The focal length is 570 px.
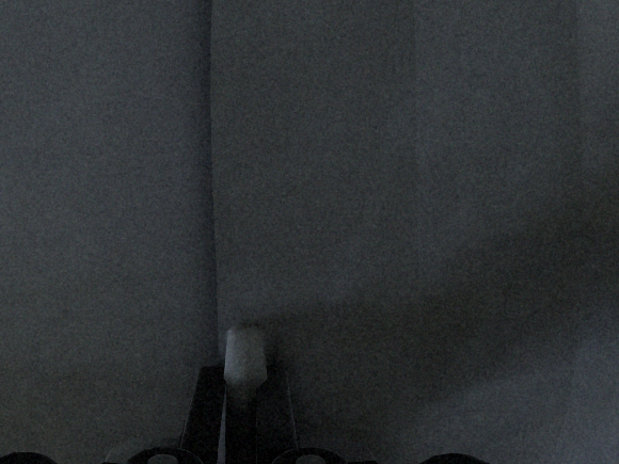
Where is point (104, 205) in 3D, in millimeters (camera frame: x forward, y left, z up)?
(128, 49, 6)

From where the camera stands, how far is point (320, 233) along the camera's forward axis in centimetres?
12.0

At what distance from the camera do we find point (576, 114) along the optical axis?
0.131 m

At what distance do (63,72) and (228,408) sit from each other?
8.5 centimetres

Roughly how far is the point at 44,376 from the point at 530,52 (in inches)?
5.85

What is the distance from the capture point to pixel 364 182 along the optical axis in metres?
0.122

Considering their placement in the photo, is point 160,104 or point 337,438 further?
point 160,104

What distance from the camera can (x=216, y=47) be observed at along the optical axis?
0.107 metres

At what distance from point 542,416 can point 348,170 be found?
0.085 m

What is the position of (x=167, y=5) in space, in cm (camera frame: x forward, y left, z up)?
(12.0, 3.3, 5.2)

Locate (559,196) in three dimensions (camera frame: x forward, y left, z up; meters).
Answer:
(0.132, -0.063, 0.007)

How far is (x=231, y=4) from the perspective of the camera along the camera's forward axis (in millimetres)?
107

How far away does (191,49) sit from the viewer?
4.84 inches

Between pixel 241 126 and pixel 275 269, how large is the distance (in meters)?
0.030

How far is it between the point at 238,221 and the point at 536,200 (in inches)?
2.84

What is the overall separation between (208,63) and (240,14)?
0.77 inches

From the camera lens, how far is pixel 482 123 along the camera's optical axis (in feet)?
0.415

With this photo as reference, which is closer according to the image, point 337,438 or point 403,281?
point 337,438

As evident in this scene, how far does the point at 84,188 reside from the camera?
0.127 m

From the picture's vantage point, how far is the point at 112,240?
13.0cm
